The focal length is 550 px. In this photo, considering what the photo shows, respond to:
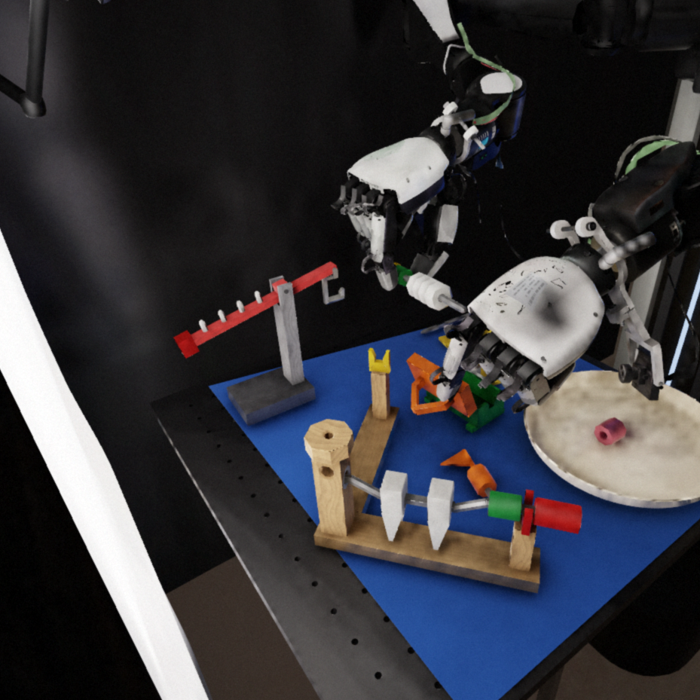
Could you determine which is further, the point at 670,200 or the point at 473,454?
the point at 473,454

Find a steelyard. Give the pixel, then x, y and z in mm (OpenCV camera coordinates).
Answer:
[279, 382], at (-85, 39, 666)

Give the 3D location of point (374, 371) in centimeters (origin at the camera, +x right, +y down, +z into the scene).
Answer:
(2.6, 2.2, 57.8)

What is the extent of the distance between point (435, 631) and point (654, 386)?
27.5 cm

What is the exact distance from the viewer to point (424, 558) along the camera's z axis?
452 millimetres

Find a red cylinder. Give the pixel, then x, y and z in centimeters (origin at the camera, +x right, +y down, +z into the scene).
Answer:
(565, 522), at (15.6, 12.5, 39.4)

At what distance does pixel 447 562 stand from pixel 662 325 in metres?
0.706

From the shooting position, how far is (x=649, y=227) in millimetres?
429

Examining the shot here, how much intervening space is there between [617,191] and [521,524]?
0.281 meters

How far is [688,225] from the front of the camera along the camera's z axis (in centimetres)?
45.0

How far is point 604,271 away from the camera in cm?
43.5

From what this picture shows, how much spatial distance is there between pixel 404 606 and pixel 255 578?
128 millimetres

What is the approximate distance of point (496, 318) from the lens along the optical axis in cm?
44.0

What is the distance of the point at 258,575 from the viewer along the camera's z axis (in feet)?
1.536

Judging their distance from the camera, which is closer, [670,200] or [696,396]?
[670,200]

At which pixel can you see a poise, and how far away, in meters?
(609, 426), 0.554 meters

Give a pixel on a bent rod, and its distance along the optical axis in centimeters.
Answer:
(509, 512), 40.5 centimeters

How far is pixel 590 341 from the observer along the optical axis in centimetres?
42.9

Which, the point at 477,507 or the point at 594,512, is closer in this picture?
the point at 477,507

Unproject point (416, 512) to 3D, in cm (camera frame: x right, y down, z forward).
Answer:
(6.2, 15.2, 51.2)

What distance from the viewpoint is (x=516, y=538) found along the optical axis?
1.377 feet
